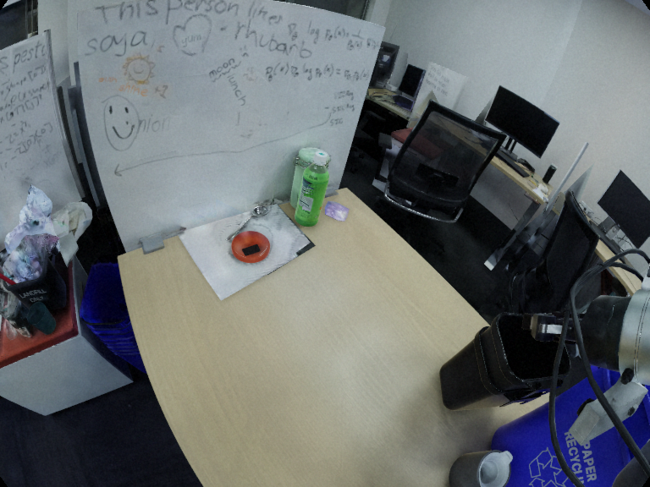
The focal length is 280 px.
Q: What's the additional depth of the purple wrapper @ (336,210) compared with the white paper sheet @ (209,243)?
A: 190 mm farther.
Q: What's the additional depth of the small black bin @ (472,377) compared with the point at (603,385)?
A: 175 mm farther.
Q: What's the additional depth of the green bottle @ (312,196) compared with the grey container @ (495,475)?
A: 365 mm farther.
